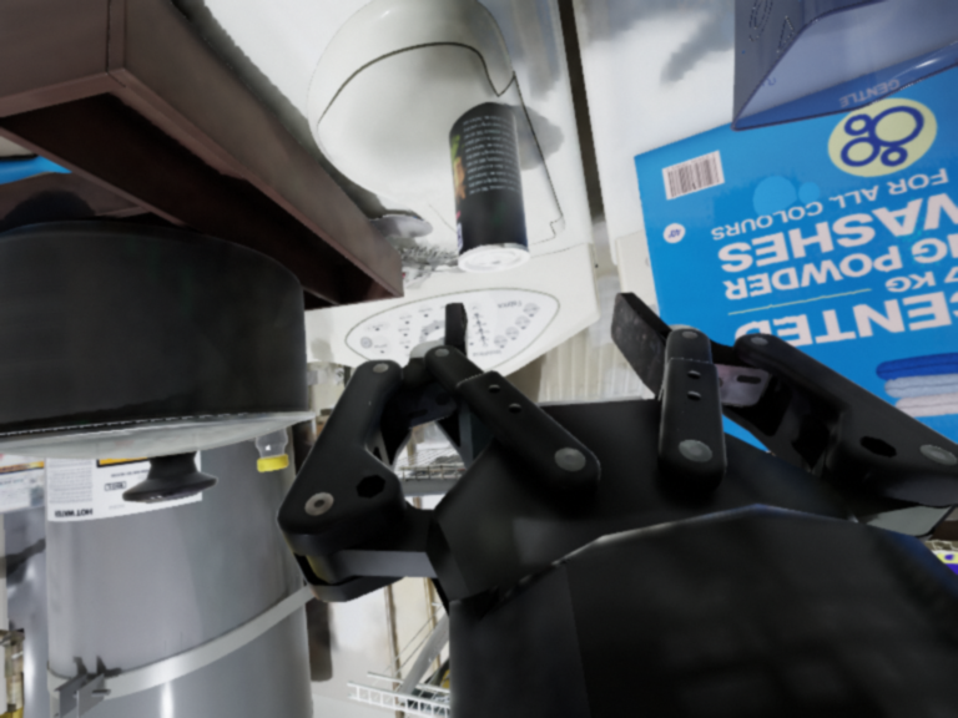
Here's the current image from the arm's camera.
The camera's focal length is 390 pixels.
what depth is the small dark spice jar at [499, 205] at
a: 6 centimeters
b: 22 centimeters
c: 44 centimeters
d: 11 centimeters
=> b: 22 centimeters
Want to know: the point at [58, 155] or the point at [197, 9], nearer the gripper tips?
a: the point at [58, 155]
b: the point at [197, 9]
=> b: the point at [197, 9]
Along the gripper's forward direction, how far do the fingertips have left to the point at [176, 354]?
a: 3 centimeters
b: 4 centimeters
c: 2 centimeters
d: 6 centimeters
=> b: 4 centimeters
How far across, left or right, is the small dark spice jar at [499, 205] from the jaws? A rough figure will do.
=> 1 centimeter to the left
how much to nudge the hand left or right for the point at [176, 354]
a: 19 centimeters to the right
b: 19 centimeters to the left
=> b: 19 centimeters to the left
